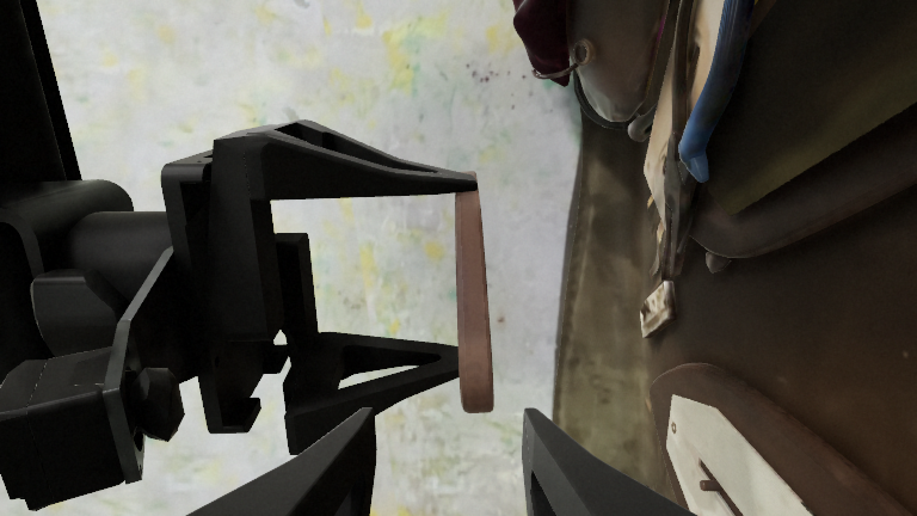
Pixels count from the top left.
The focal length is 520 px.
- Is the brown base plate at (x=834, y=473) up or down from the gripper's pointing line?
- down
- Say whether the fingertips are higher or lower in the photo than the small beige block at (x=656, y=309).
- lower
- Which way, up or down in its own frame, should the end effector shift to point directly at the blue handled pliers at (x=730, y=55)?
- up
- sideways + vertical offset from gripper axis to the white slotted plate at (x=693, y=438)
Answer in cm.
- right: 14.1 centimeters and down: 12.4 centimeters
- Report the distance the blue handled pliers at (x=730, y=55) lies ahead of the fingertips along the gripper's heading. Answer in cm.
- about 13.8 centimeters
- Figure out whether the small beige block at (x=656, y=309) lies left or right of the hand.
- right
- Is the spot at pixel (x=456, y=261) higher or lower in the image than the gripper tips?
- higher
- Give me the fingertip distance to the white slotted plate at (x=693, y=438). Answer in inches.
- about 9.5 inches
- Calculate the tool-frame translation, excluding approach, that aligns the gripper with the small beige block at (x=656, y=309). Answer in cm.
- right: 14.7 centimeters and down: 8.4 centimeters
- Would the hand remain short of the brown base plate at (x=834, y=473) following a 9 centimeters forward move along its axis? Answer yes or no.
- no
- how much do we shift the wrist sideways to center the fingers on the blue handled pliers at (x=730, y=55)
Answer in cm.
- right: 11.9 centimeters
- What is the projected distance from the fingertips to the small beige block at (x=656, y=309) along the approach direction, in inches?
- about 9.6 inches
